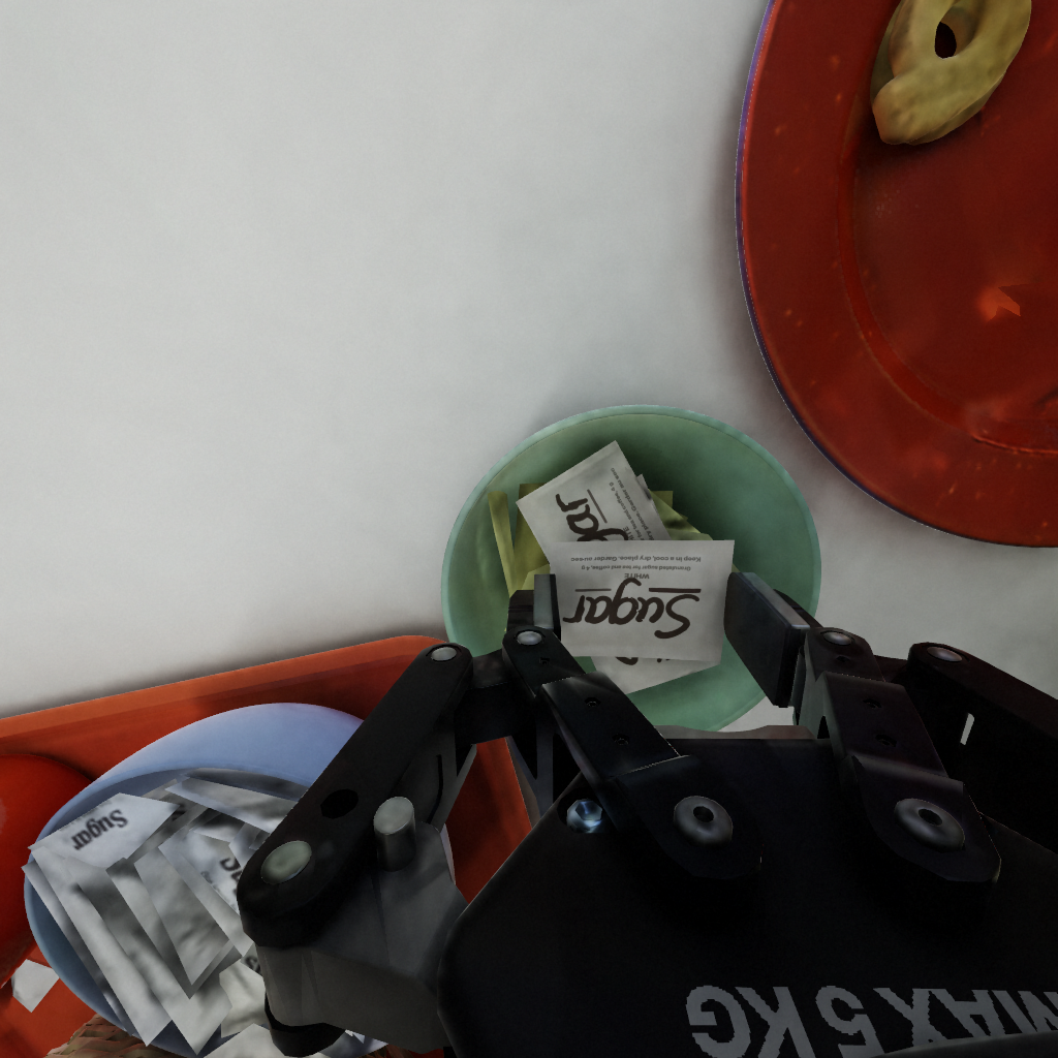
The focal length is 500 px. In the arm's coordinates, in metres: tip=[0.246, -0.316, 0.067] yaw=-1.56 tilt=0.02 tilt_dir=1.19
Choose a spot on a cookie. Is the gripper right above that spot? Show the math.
Cookie: at (907, 112)
Where the gripper would land: (629, 586)
Offset right in the image ≈ 0.080 m
Offset up in the image ≈ 0.142 m
Image right, in the arm's axes = (cos(yaw), sin(yaw)) = (cos(-1.56), sin(-1.56)) = (0.011, -1.000)
Image up, in the arm's axes = (-sin(yaw), cos(yaw)) = (1.000, 0.011)
Move = offset right * image right + offset up * image up = 0.080 * (0.011, -1.000) + 0.142 * (1.000, 0.011) = (0.143, -0.078) m
Goal = tip + move = (0.246, -0.316) + (0.143, -0.078) = (0.389, -0.394) m
Length of the move = sqrt(0.143^2 + (-0.078)^2) = 0.163 m
Lined up (within 0.02 m)? 0.163 >= 0.02, so no
